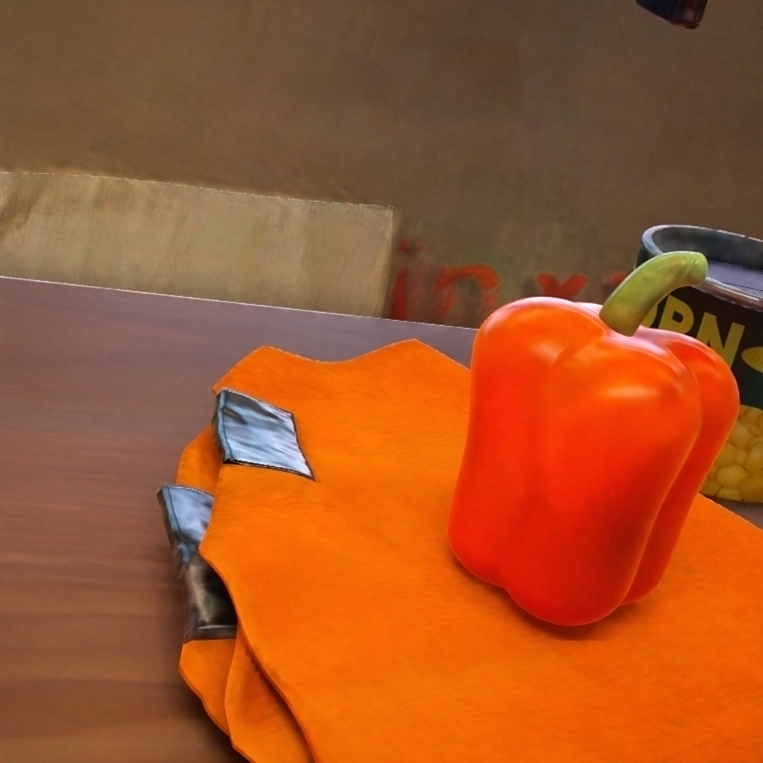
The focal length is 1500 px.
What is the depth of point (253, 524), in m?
0.27
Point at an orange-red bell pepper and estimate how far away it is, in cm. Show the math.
Location: (605, 484)
Endpoints: (569, 625), (619, 285)
Apparent span = sqrt((619 - 569)^2 + (625 - 285)^2) = 344 px
Physical span: about 6.2 cm
Distance = focal length * physical span / apparent span = 1500 * 6.2 / 344 = 27.0 cm
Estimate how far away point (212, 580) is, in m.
0.27
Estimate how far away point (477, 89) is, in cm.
47.9
